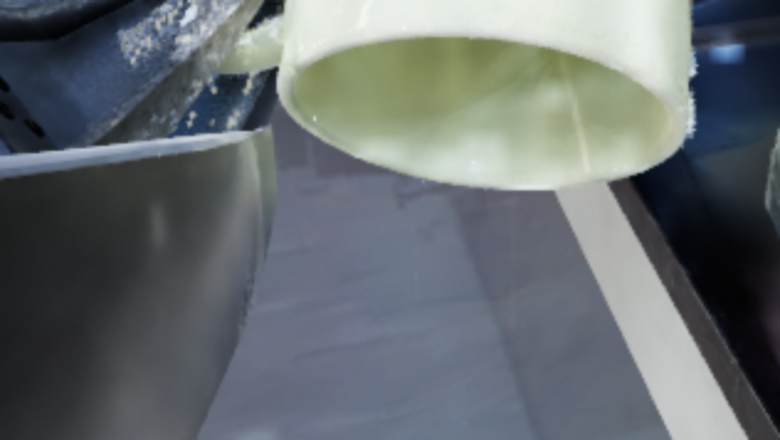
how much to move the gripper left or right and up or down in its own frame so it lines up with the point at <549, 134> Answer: 1.6 centimeters right; 4.3 centimeters down
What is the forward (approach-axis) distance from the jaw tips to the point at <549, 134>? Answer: 11.5 centimeters
